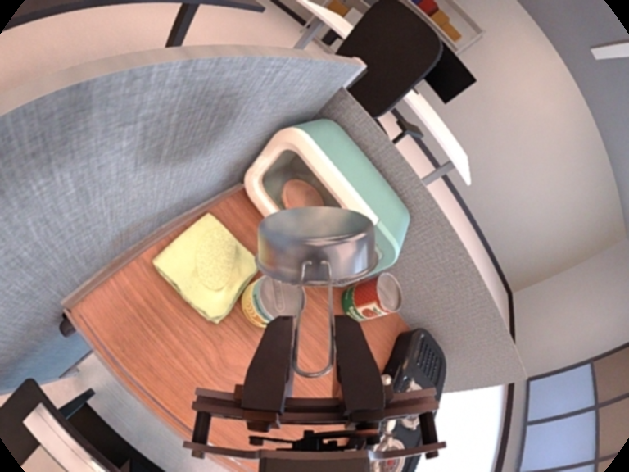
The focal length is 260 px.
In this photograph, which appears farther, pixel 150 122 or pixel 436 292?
pixel 436 292

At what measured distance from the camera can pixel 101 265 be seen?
21.6 centimetres

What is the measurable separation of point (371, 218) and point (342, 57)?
0.677ft

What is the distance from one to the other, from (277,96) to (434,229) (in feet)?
1.00

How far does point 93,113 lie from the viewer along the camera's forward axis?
0.08 metres

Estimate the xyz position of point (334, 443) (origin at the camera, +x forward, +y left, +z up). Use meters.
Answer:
(0.070, -0.007, -0.074)

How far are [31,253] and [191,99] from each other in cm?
15.6

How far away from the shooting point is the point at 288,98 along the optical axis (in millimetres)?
253

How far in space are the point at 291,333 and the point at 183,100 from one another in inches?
5.91

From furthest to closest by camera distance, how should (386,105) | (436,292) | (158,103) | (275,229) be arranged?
(386,105) > (436,292) > (275,229) > (158,103)

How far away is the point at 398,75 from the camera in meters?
0.91

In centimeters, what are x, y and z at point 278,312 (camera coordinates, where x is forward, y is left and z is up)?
(29.2, 4.3, -9.0)

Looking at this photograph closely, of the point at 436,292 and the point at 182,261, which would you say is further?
the point at 436,292

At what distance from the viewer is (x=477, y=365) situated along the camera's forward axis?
0.48 m

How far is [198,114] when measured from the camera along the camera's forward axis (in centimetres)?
16.1

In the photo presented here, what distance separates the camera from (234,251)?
1.100 feet

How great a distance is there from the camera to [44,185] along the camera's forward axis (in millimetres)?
81
